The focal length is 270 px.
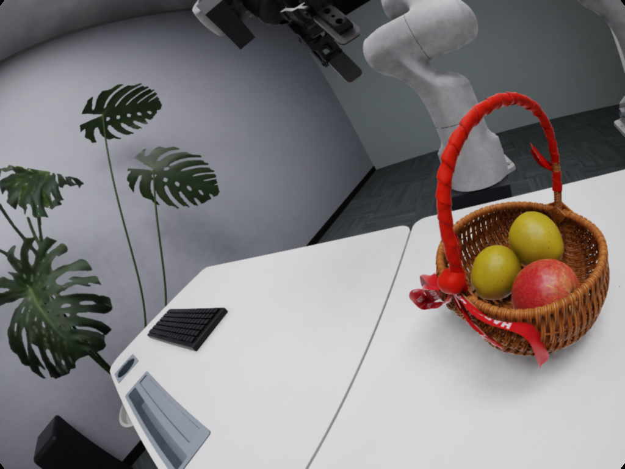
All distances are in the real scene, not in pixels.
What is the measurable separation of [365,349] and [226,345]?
11.76 inches

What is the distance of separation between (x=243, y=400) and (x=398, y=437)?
232mm

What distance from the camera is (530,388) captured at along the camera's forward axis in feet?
0.495

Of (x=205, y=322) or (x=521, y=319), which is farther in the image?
(x=205, y=322)

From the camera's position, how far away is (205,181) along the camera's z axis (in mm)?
1375

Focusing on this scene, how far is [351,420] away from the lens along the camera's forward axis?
0.756ft

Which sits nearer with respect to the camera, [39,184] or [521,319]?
[521,319]

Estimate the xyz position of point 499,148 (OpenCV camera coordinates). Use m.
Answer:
(0.387, -0.178, 0.438)

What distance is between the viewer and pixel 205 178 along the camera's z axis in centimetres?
137.6

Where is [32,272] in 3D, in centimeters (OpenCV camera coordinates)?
(-115.1, 15.4, 65.0)

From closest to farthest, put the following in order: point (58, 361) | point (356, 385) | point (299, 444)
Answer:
1. point (299, 444)
2. point (356, 385)
3. point (58, 361)

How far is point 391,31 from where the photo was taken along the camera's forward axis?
0.392 metres

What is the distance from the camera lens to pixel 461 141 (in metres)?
0.146

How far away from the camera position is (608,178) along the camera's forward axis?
244mm

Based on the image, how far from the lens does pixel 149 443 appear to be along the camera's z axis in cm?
30.0

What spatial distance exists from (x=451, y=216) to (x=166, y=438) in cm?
58.4

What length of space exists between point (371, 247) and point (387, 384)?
30.5 cm
